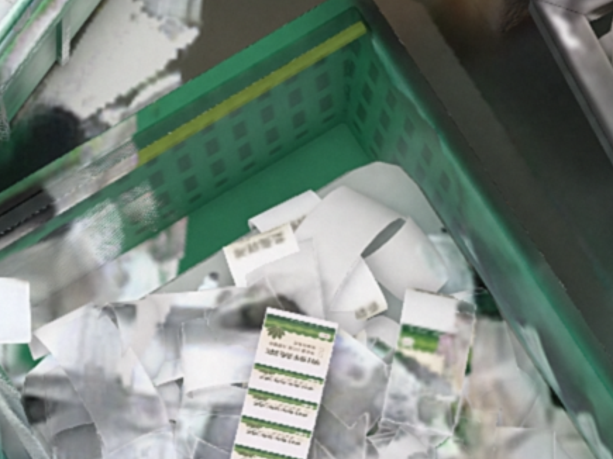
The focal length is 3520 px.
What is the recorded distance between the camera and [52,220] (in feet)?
8.418

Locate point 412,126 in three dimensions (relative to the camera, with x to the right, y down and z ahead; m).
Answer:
(0.077, -0.075, 2.565)

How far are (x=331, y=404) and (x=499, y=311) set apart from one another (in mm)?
144

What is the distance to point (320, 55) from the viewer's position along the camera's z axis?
2532 mm

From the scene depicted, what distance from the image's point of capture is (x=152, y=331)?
254.0 centimetres

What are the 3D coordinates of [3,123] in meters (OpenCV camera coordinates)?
(-0.228, -0.080, 2.644)

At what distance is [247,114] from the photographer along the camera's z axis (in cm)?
260.3

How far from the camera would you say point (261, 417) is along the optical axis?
8.155 ft

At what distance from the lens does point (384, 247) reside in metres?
2.553

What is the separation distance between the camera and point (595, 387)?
2.497 m

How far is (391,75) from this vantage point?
254.2cm

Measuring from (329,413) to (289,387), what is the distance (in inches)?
1.45

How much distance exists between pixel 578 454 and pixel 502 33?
381 millimetres

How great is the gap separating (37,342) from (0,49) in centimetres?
22.0

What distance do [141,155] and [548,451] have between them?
0.359 m

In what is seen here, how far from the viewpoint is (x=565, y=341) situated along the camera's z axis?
2.502 meters

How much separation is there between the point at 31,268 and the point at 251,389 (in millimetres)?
232

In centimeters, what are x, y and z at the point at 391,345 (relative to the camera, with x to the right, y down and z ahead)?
(6.1, 8.3, 252.1)
